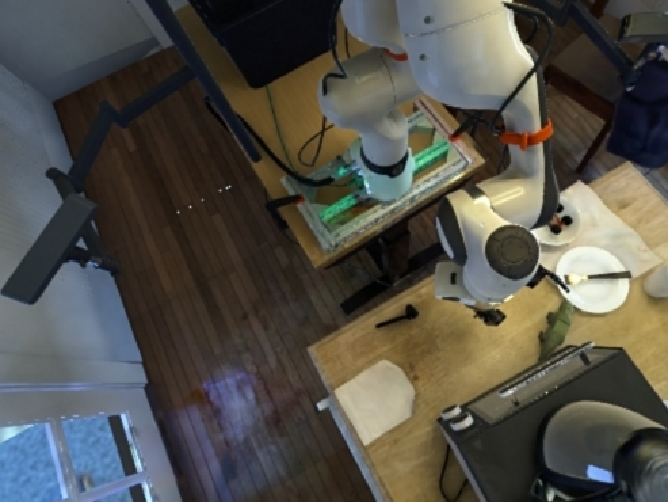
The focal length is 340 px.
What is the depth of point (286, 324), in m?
1.811
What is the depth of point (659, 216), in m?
0.903
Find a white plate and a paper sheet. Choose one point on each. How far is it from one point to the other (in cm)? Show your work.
White plate: pixel (588, 289), depth ≈ 85.4 cm
Paper sheet: pixel (377, 387), depth ≈ 82.1 cm
Difference in the image plane ≈ 58.1 cm
Depth difference = 85.4 − 82.1 = 3.3 cm
Total distance = √(difference in the image plane² + depth difference²) = √(58.1² + 3.3²) = 58.2 cm
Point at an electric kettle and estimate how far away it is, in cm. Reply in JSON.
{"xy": [645, 466], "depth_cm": 39.1}
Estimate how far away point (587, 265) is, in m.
0.871
